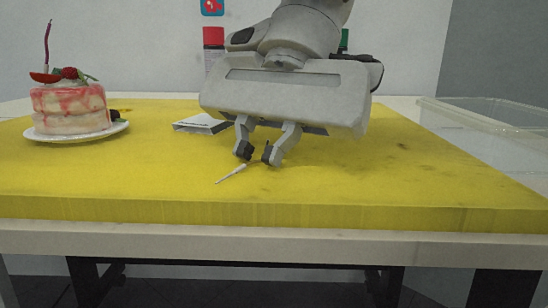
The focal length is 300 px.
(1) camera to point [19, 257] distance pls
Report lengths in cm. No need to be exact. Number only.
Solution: 125
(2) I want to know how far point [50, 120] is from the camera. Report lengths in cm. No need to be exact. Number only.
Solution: 38
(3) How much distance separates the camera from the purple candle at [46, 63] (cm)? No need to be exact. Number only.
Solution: 40
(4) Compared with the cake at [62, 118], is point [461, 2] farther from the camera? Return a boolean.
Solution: true
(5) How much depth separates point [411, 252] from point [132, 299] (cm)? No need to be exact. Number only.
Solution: 92
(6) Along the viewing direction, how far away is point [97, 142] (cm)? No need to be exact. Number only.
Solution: 39
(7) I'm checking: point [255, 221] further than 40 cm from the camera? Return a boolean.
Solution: false
